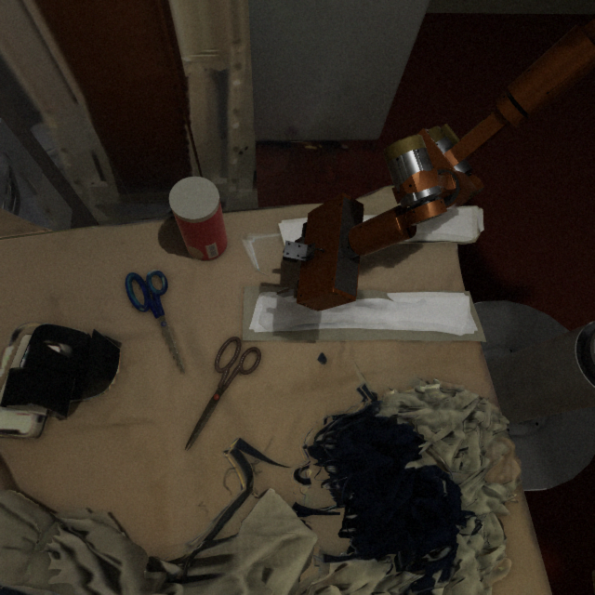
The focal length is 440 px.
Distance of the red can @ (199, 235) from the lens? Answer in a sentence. From where the picture was taken, the red can @ (199, 235) is about 753 millimeters away.
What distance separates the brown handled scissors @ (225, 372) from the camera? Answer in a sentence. The distance from the camera to the brown handled scissors @ (225, 372) comes out to 770 millimeters.
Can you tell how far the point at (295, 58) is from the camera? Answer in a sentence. The camera is separated from the point at (295, 58) by 1473 millimeters.
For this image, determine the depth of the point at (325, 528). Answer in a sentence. The point at (325, 528) lies at roughly 706 millimeters from the camera.
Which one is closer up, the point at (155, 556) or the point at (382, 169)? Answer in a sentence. Of the point at (382, 169) and the point at (155, 556), the one nearer the lens is the point at (155, 556).
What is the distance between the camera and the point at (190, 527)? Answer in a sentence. The camera sees the point at (190, 527) at a depth of 695 millimeters.
